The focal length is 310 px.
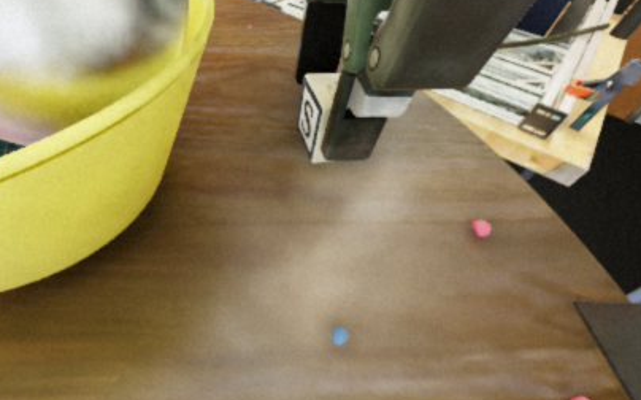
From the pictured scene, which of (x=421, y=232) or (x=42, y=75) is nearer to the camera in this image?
(x=42, y=75)

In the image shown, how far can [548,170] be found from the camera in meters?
0.492

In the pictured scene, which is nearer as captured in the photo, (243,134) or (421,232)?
(421,232)

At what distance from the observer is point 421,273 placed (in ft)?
0.417

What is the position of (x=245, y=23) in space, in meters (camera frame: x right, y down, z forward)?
(-0.066, -0.137, 0.259)

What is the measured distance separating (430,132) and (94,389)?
0.199 meters

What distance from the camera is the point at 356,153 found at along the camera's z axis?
141 mm

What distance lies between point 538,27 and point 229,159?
29.07 inches

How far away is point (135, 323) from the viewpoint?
87mm

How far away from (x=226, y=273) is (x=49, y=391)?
6.3cm

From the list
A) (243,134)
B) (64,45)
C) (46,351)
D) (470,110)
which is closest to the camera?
(64,45)

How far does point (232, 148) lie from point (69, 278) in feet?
0.308

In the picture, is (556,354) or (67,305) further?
(556,354)

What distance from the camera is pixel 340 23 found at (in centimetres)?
16.6

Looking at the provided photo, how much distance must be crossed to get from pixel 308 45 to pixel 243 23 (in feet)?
0.409

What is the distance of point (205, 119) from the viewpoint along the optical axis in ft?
0.549

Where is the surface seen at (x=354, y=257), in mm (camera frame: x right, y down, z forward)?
(11, 25, 125)

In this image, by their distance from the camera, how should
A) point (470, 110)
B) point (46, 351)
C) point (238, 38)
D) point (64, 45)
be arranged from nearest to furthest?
point (64, 45)
point (46, 351)
point (238, 38)
point (470, 110)

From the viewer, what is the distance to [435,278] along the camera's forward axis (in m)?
0.127

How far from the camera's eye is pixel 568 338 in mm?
121

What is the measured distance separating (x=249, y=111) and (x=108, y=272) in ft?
0.385

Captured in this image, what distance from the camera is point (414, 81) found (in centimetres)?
9.1

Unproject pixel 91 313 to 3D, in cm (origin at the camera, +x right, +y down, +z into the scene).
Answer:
(-7.8, 3.8, 8.5)
